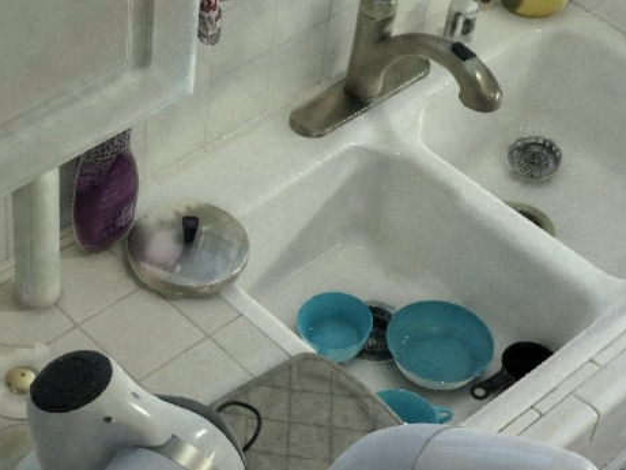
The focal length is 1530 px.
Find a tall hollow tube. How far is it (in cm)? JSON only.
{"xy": [29, 254], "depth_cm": 178.9}
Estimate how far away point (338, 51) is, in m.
2.18
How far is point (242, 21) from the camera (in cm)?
197.1
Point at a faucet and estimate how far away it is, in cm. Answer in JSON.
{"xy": [374, 41], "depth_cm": 207.6}
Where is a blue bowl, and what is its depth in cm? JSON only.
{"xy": [447, 363], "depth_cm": 208.2}
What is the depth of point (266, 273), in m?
2.13
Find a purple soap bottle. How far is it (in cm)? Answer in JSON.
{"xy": [94, 202], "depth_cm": 185.6}
